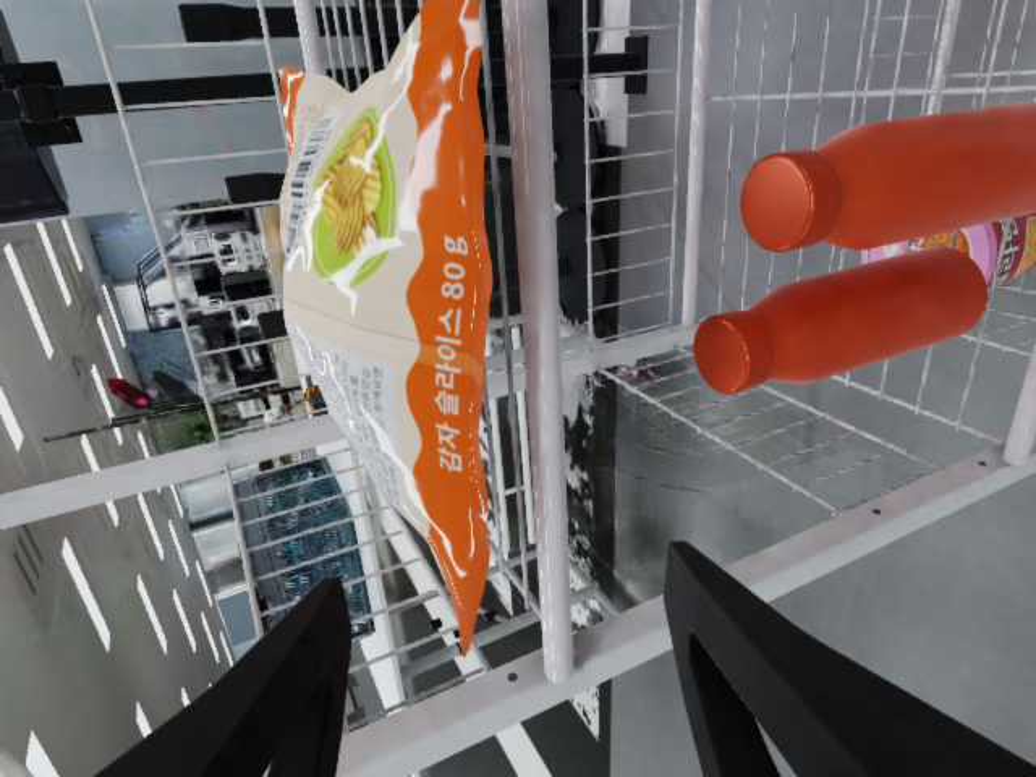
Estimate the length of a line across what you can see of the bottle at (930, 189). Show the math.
True size ≈ 4.7 cm
Endpoints: (921, 116), (937, 234)
Size in pixels = √((937 - 921)² + (234 - 116)²) = 119 px
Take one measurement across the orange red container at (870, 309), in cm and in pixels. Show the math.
True size ≈ 4.7 cm
Endpoints: (857, 265), (885, 359)
Size in pixels = √((885 - 857)² + (359 - 265)²) = 98 px
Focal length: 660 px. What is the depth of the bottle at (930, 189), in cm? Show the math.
Depth = focal length × true size / size in pixels = 660 × 4.7 / 119 = 26.1 cm
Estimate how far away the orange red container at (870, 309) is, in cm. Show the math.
Depth = focal length × true size / size in pixels = 660 × 4.7 / 98 = 31.7 cm
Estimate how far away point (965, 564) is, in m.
1.01
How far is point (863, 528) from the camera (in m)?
0.29
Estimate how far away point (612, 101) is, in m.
1.51
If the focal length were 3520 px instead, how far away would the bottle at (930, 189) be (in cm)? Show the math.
Depth = focal length × true size / size in pixels = 3520 × 4.7 / 119 = 139.0 cm
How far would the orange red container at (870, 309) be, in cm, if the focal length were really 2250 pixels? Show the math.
Depth = focal length × true size / size in pixels = 2250 × 4.7 / 98 = 107.9 cm
